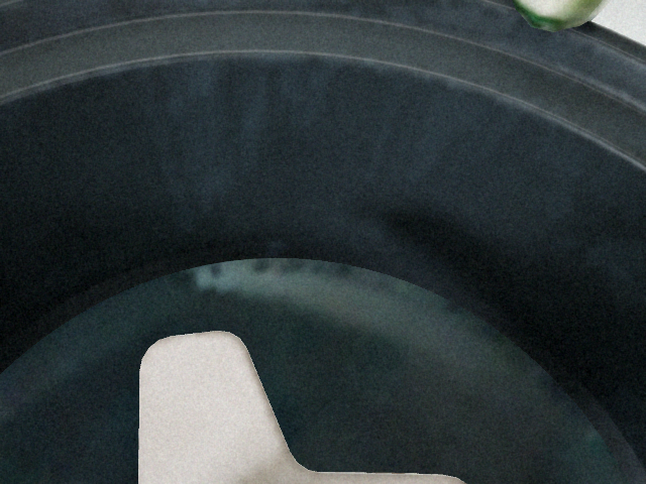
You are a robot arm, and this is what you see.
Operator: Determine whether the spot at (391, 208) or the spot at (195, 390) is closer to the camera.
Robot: The spot at (195, 390).
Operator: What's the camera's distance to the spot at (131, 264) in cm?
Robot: Roughly 15.7 cm.
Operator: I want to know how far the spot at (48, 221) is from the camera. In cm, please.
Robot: Roughly 13.2 cm.
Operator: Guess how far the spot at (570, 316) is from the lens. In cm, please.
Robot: Roughly 14.0 cm.
